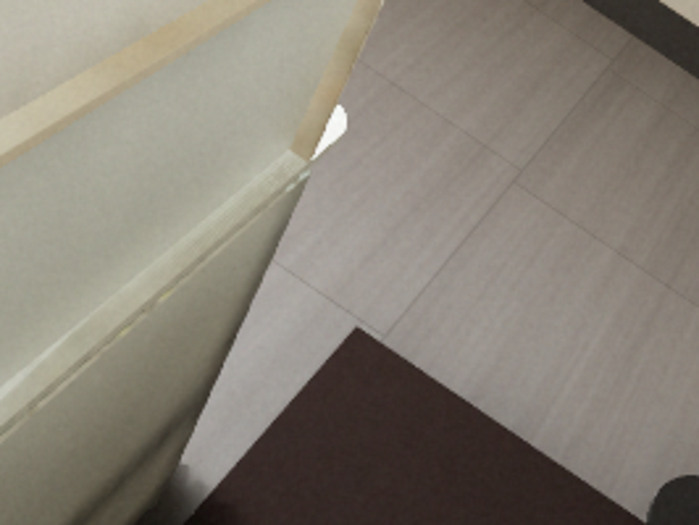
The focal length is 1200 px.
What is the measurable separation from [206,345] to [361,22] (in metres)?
0.338

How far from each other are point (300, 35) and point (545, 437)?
3.318ft

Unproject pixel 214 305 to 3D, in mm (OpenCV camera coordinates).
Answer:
(-117, 39, 1067)

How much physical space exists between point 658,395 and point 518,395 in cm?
27.9

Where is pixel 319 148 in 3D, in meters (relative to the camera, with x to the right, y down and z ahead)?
(-0.026, -0.101, 1.100)

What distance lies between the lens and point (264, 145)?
3.277 ft

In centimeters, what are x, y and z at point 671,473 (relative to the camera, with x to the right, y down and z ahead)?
(49.8, 32.6, 180.7)

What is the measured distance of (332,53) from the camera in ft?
3.321

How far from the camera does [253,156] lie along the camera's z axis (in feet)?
3.247

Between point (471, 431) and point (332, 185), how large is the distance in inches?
20.19

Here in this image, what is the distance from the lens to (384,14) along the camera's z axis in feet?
8.050

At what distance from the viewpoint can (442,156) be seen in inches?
85.85

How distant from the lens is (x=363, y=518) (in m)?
1.524

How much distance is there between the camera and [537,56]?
2.578 metres

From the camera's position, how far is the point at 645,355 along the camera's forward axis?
78.42 inches

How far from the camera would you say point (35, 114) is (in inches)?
22.81
